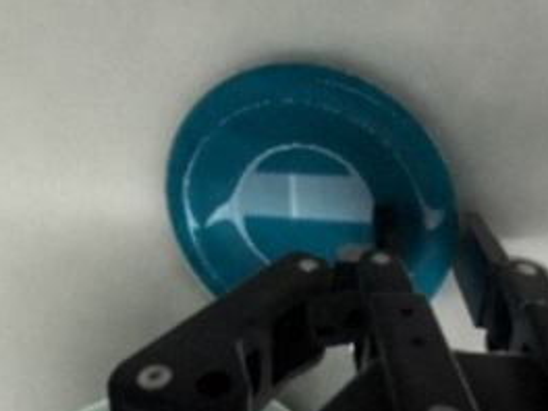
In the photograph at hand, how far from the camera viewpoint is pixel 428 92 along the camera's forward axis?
0.156 metres

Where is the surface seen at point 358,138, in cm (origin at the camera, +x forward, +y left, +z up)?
(16.0, -2.9, 2.2)

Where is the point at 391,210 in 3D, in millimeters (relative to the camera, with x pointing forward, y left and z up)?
(161, -40, -1)

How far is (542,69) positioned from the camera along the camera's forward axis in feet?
0.468

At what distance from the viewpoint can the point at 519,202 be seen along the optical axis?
6.25 inches

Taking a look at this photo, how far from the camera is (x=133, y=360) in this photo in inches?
3.60

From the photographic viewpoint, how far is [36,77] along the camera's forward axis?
0.202m

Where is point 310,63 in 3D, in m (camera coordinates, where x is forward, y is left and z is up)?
(0.165, -0.014, 0.047)

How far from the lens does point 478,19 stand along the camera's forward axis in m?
0.144

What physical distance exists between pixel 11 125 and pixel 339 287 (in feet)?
0.515

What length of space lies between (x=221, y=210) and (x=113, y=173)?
1.86 inches

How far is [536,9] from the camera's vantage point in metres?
0.138

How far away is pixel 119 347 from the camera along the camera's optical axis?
241 millimetres

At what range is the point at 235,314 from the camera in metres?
0.104
